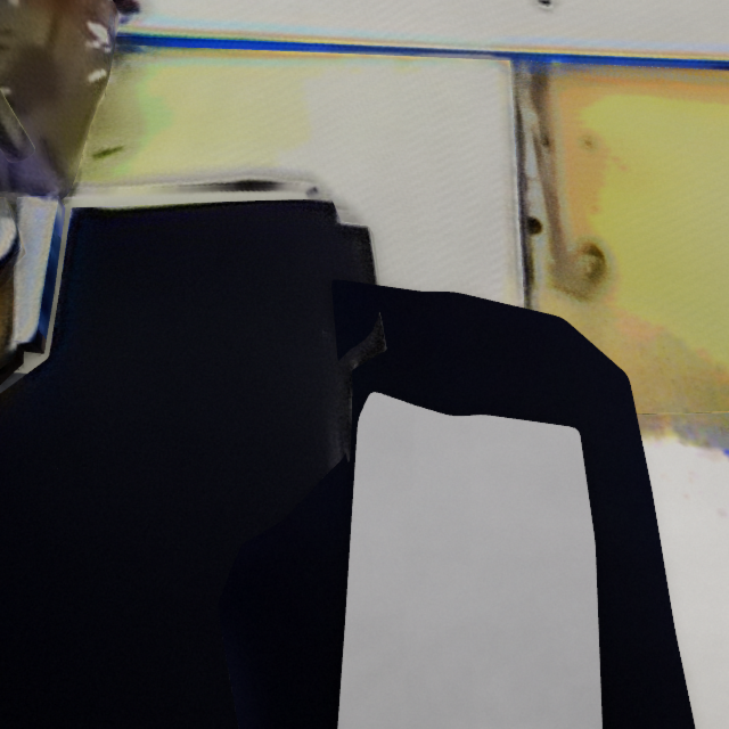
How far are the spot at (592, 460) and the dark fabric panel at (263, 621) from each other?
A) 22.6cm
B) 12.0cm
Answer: A) 22.6cm
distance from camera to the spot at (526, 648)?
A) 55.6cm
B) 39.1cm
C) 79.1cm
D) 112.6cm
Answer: B) 39.1cm
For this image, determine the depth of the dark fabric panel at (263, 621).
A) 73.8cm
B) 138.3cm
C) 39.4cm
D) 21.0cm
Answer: C) 39.4cm
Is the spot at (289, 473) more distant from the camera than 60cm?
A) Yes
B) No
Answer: B) No
